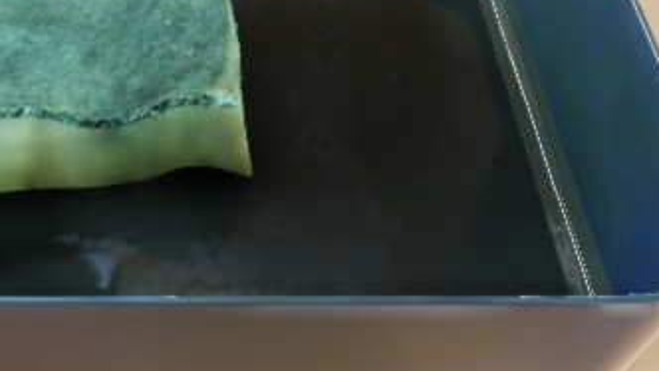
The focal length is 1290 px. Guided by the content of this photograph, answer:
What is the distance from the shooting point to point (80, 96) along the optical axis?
27.1cm

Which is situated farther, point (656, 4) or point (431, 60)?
point (656, 4)

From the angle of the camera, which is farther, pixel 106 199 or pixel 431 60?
pixel 431 60

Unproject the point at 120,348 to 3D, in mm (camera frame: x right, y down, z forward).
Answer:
(-36, 28, 224)

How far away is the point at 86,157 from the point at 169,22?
0.113 feet

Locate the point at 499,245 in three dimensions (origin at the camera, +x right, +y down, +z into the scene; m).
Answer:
(0.037, 0.013, 0.287)

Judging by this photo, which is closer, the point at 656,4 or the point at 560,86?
the point at 560,86

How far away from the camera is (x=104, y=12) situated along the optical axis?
0.282m

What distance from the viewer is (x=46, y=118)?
0.879ft

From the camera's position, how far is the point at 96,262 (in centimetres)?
26.8

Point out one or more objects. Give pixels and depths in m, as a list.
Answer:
- green sponge [145,94]: 0.269 m

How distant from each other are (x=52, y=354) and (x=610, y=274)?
120 millimetres

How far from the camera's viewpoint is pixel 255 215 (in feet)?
0.928

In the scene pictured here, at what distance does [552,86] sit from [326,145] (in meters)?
0.056

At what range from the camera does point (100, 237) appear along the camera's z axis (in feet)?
0.894

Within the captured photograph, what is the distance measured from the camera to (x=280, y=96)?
30.9 centimetres

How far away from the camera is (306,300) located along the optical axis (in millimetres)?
217

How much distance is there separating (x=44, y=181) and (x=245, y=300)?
81mm
